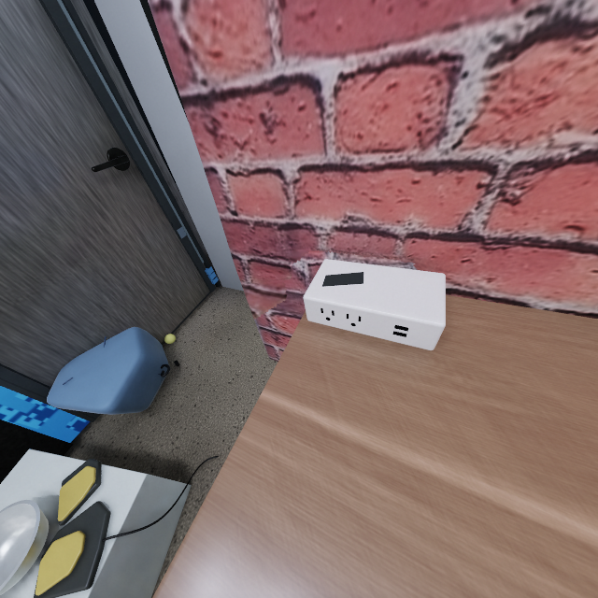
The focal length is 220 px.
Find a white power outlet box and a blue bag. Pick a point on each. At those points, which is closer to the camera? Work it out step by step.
White power outlet box: pixel (356, 295), depth ≈ 23.5 cm
Blue bag: pixel (80, 384), depth ≈ 93.7 cm
Depths: 23.5 < 93.7
Answer: white power outlet box
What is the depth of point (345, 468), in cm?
17.1
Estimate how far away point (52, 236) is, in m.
0.928
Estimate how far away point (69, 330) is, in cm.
103.0
